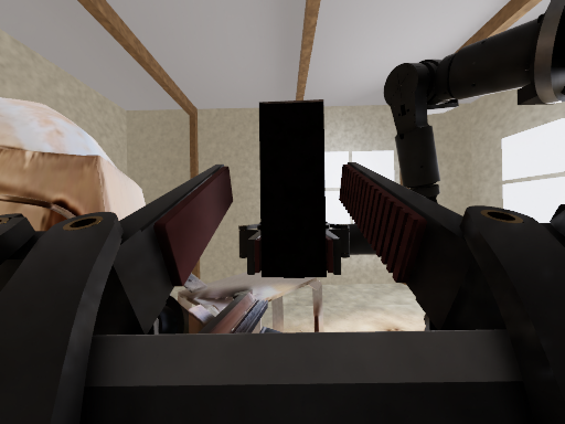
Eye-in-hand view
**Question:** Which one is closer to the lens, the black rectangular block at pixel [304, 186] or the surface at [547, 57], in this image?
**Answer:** The black rectangular block at pixel [304, 186].

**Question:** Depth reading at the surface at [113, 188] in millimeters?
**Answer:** 206 millimeters.

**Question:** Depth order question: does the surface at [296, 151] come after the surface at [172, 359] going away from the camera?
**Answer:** Yes.

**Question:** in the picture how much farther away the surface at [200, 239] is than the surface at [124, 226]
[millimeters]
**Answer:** 25 millimeters.

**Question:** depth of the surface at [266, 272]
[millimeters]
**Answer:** 142 millimeters.

